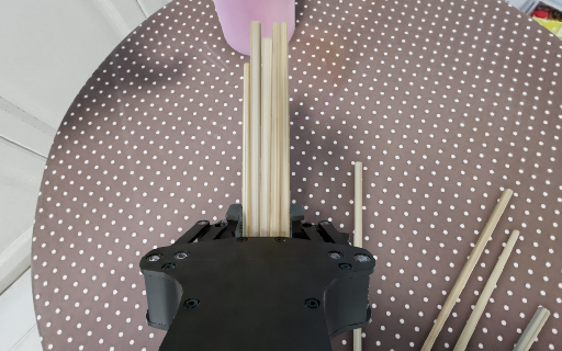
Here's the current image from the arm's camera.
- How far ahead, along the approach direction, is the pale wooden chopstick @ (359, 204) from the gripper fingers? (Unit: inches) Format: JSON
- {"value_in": 3.4}
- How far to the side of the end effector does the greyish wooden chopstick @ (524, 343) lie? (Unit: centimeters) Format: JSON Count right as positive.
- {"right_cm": 19.8}
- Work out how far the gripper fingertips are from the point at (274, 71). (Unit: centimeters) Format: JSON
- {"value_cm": 9.0}
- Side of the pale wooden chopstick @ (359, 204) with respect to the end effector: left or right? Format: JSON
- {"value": "right"}
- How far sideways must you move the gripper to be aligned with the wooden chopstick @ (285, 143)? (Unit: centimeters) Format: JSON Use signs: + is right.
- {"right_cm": 1.2}
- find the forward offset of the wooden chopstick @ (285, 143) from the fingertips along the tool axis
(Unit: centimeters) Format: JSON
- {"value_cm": 0.8}
